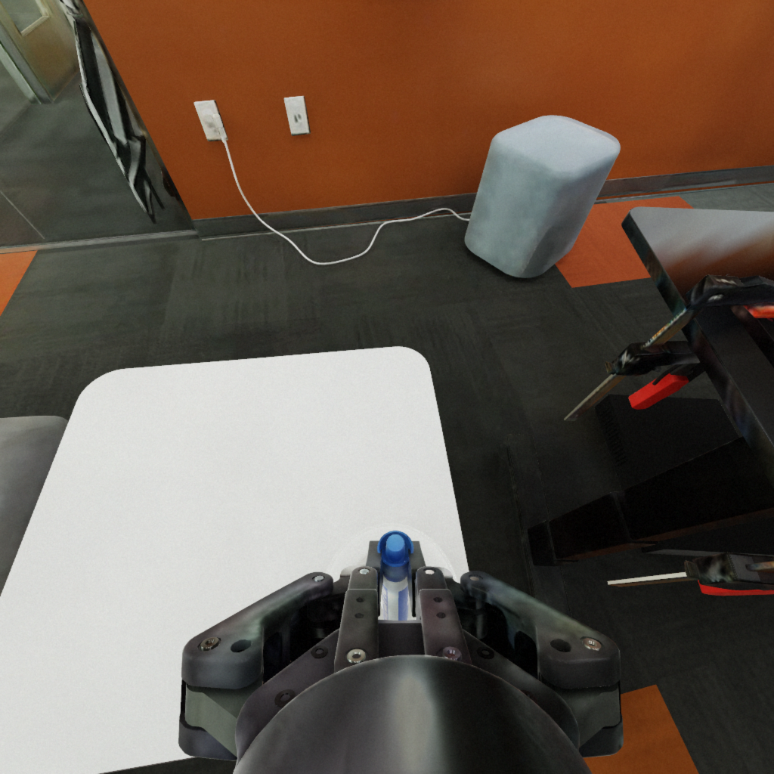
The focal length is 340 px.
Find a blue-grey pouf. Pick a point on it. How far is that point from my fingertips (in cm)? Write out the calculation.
Where the fingertips would meet: at (394, 559), depth ≈ 19.1 cm
Blue-grey pouf: at (512, 208), depth ≈ 125.1 cm
Ahead = object depth - fingertip depth = 125.1 - 19.1 = 106.0 cm
Right of the fingertips ≈ 46.5 cm
Down from the fingertips ≈ -76.1 cm
Total distance = √(ahead² + right² + down²) = √(106.0² + 46.5² + (-76.1)²) = 138.5 cm
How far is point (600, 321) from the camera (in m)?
1.339
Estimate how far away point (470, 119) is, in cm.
138.9
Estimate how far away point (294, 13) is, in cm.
105.2
